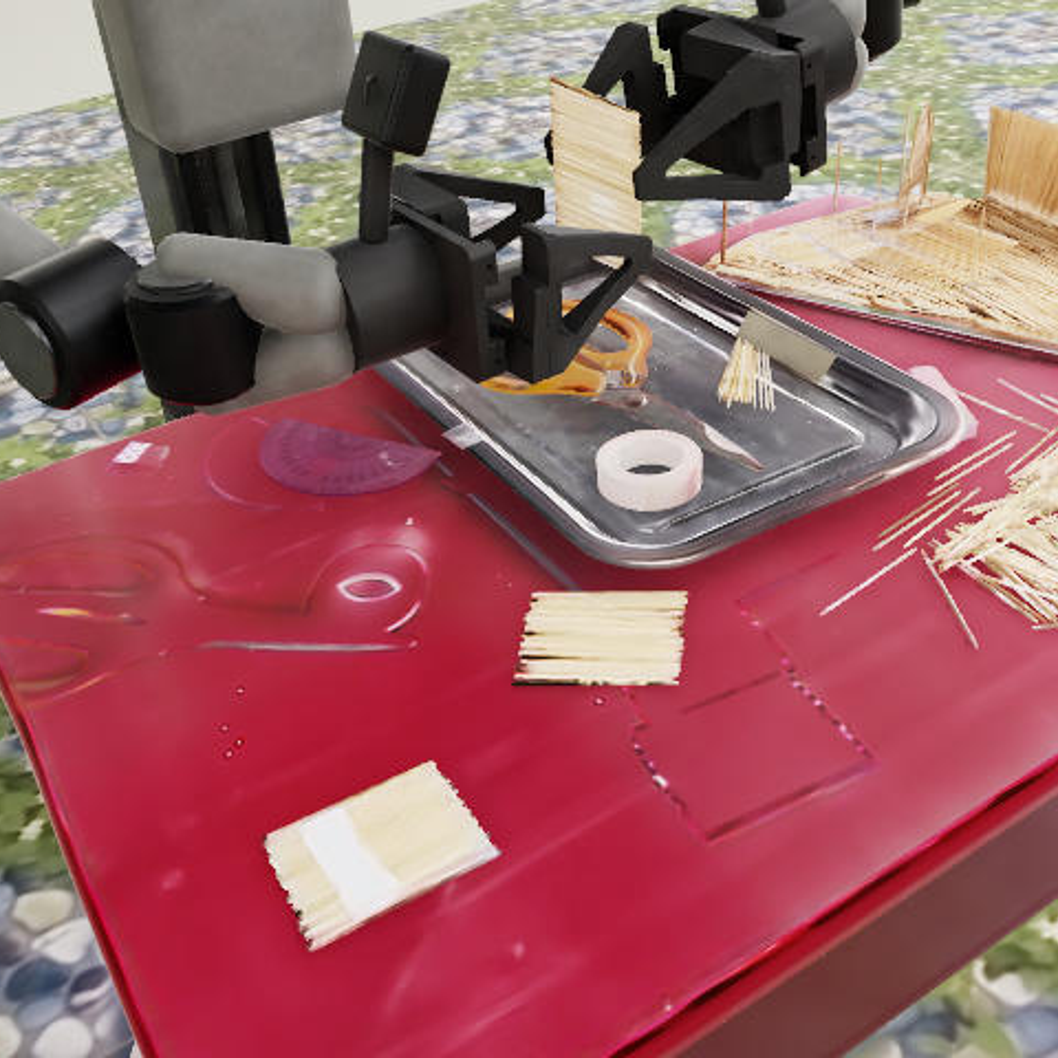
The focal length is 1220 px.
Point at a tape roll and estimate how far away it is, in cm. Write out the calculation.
Position in the image: (620, 492)
Opposite edges: (597, 470), (700, 470)
Span in pixels = 700 − 597 = 103 px
Real span ≈ 4.7 cm
Distance = focal length × real span ÷ span in pixels = 1220 × 4.7 ÷ 103 = 55.7 cm
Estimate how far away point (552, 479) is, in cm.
59.8
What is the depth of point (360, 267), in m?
0.527
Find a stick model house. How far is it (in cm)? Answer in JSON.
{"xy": [1026, 261], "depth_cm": 71.6}
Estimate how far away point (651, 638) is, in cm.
49.6
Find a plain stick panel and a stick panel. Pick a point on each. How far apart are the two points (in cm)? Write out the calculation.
Plain stick panel: at (585, 633), depth ≈ 50.2 cm
Stick panel: at (375, 873), depth ≈ 41.1 cm
Difference in the image plane ≈ 10.8 cm
Depth difference = 50.2 − 41.1 = 9.1 cm
Total distance = √(difference in the image plane² + depth difference²) = √(10.8² + 9.1²) = 14.1 cm
